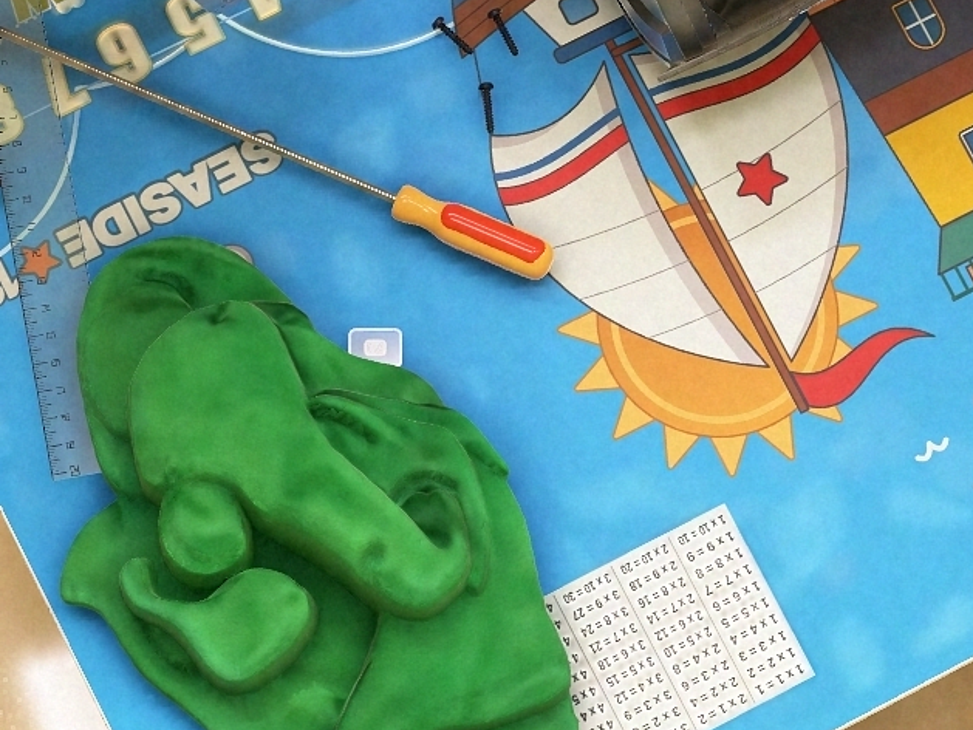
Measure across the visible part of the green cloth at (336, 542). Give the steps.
True size ≈ 14.3 cm
Edges: (155, 688), (477, 429)
Size in the image = √((477 − 155)² + (688 − 429)²) = 413 px
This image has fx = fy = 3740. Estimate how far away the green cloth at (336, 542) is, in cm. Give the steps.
Depth = focal length × true size / size in the image = 3740 × 14.3 / 413 = 129.5 cm
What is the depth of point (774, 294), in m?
1.335
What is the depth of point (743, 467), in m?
1.326
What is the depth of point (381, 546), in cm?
126.1
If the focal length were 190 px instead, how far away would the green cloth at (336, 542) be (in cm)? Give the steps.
Depth = focal length × true size / size in the image = 190 × 14.3 / 413 = 6.6 cm
